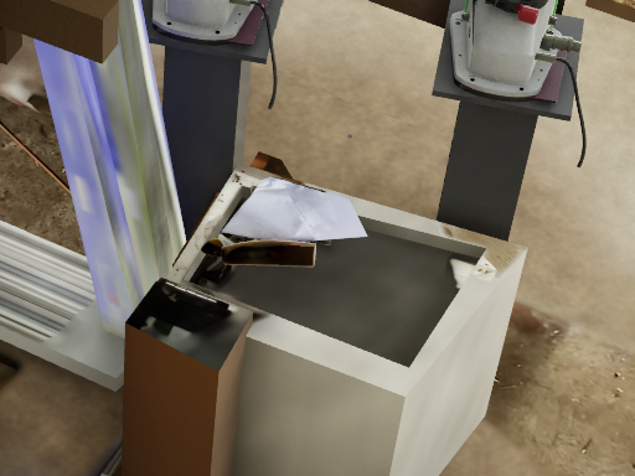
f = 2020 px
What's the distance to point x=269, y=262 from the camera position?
approximately 3.34 m
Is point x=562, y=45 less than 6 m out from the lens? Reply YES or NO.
YES
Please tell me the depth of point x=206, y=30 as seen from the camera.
approximately 3.27 m
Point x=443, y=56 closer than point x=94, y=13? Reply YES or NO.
NO
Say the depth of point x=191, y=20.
approximately 3.27 m
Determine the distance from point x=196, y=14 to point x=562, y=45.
approximately 0.59 m
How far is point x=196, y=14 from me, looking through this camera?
approximately 3.26 m
